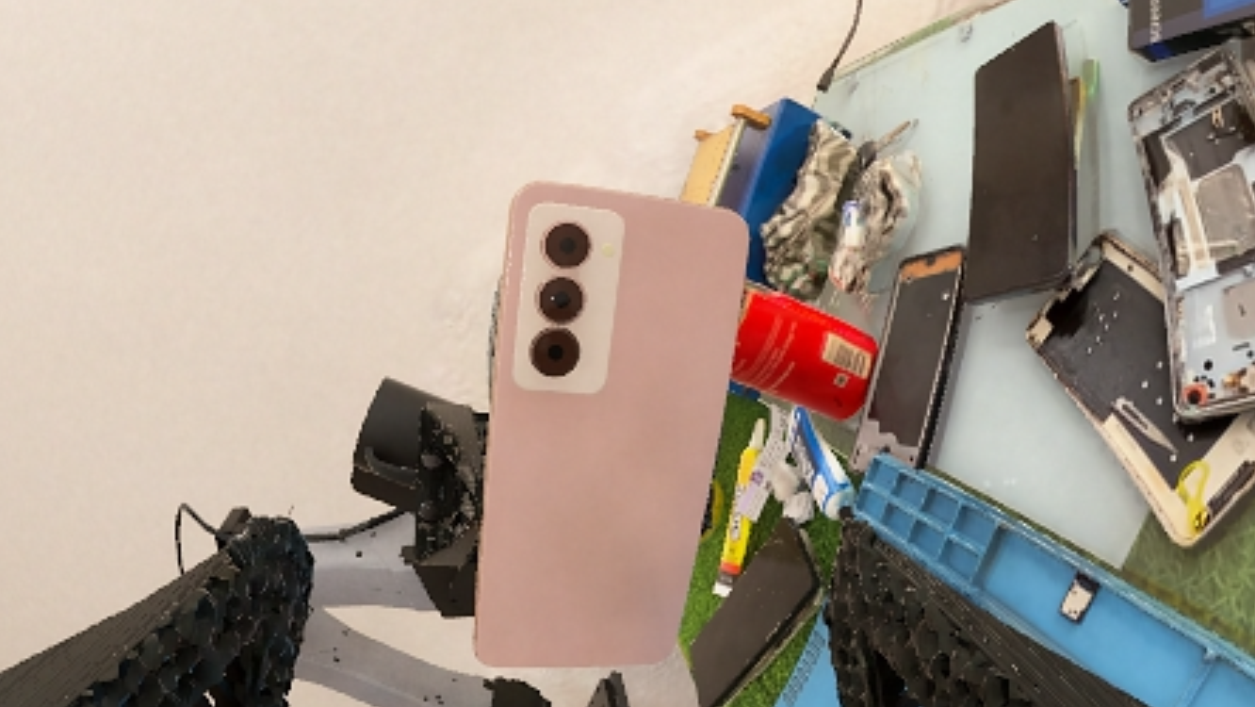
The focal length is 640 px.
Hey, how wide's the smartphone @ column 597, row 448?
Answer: 7.3 cm
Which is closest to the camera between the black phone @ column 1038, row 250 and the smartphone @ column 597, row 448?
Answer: the smartphone
